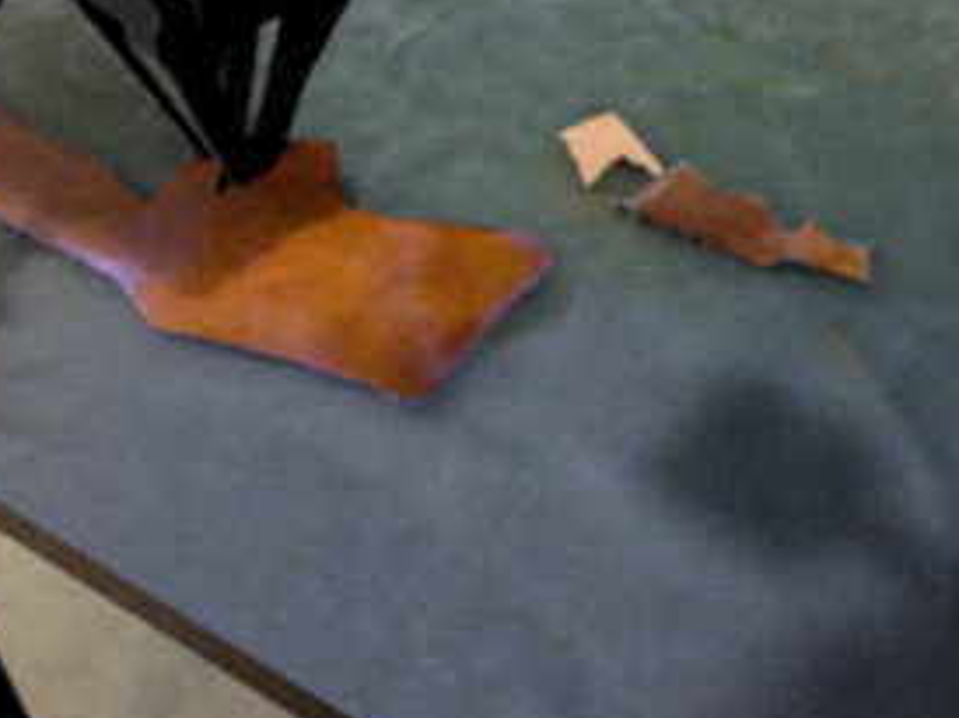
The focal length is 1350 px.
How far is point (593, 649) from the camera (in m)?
0.307
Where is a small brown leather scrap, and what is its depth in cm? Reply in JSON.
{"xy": [764, 243], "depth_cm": 39.5}
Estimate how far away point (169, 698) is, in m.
1.220
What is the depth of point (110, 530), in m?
0.338
